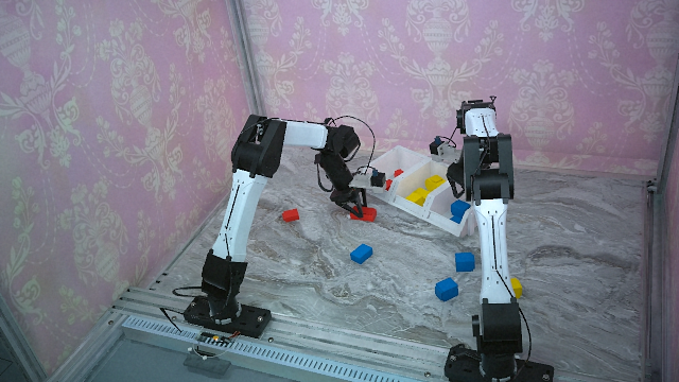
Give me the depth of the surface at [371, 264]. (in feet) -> 5.2 feet
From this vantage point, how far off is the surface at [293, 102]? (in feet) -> 6.8 feet
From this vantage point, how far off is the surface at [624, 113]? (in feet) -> 5.5 feet
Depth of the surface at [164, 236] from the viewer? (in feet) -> 5.8 feet
